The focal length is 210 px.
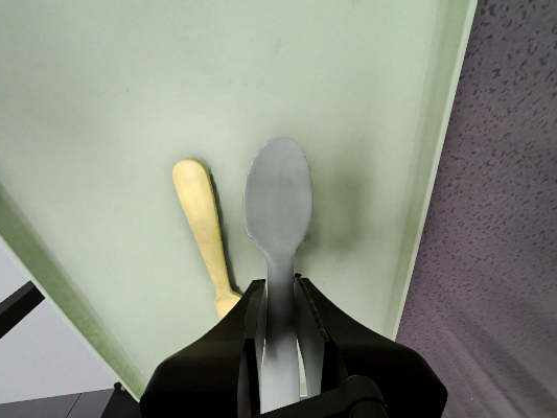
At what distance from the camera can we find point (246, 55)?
0.10m

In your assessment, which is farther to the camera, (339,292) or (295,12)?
(339,292)

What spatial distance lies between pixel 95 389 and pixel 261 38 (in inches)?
24.33

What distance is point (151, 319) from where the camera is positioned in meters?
0.18

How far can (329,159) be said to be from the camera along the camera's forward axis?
0.13 meters

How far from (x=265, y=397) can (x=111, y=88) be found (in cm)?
18.1

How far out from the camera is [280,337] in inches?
4.20

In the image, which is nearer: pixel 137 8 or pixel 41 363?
pixel 137 8

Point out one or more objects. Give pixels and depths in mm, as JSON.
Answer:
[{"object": "yellow fork", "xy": [196, 213], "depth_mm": 130}, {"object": "spoon", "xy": [283, 206], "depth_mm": 101}]

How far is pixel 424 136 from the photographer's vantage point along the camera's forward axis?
0.405 ft

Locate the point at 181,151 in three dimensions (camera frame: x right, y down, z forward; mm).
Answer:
(-56, -33, 122)

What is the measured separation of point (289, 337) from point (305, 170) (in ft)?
0.27

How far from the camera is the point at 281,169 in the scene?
3.68 inches

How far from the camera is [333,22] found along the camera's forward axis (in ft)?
0.33

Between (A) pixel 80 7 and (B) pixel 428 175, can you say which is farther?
(B) pixel 428 175

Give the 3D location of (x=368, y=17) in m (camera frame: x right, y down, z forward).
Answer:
(0.042, -0.089, 0.101)

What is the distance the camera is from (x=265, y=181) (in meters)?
0.09

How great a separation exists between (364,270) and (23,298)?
0.35 m
